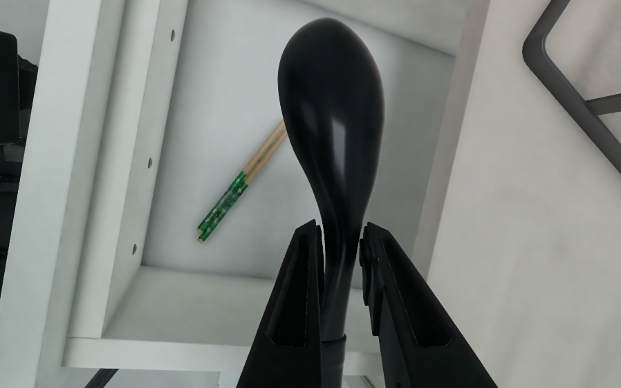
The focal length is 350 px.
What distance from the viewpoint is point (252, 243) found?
35.9 cm

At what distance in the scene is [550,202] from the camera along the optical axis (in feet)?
0.68

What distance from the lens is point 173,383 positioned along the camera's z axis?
93.9 cm

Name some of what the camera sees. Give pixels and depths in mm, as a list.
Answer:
- dark gray rack [545,67]: 186 mm
- black spoon [333,72]: 109 mm
- wooden chopstick [226,198]: 339 mm

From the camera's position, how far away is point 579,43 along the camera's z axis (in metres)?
0.20

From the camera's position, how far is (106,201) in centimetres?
18.9

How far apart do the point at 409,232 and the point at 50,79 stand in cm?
36.6

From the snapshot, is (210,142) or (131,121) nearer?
(131,121)

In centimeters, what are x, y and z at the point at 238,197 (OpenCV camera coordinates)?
(-7.2, 0.4, 34.3)

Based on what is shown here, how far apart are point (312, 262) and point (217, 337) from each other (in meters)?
0.16

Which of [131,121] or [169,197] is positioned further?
[169,197]

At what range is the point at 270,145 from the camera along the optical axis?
1.163ft

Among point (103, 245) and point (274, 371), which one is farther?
point (103, 245)

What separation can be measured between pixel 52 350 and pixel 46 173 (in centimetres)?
9.2

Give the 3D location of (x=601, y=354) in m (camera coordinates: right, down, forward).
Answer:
(0.193, 0.107, 0.237)

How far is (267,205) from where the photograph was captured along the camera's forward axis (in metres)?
0.36

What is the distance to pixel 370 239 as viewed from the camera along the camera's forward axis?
0.371 feet

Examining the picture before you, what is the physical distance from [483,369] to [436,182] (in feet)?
0.45
